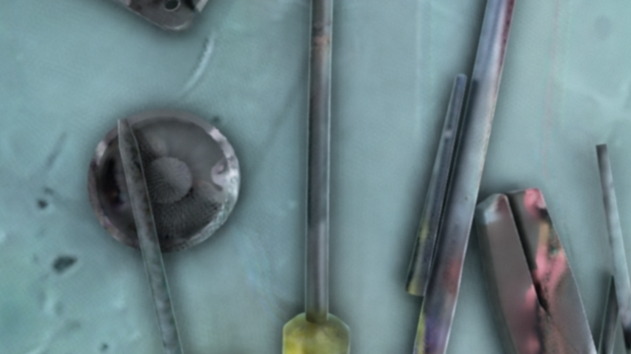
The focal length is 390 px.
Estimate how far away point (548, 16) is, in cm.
12.8
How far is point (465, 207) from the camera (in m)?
0.110
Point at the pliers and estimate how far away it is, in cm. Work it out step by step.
Position in the image: (540, 296)
Edges: (499, 330), (582, 303)
Size in pixels = √((582 − 499)² + (330 − 303)²) = 87 px
True size ≈ 2.5 cm
Depth = focal length × true size / size in pixels = 390 × 2.5 / 87 = 11.2 cm
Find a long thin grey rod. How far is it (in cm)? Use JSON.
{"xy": [618, 273], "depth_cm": 11.7}
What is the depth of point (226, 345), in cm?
10.9
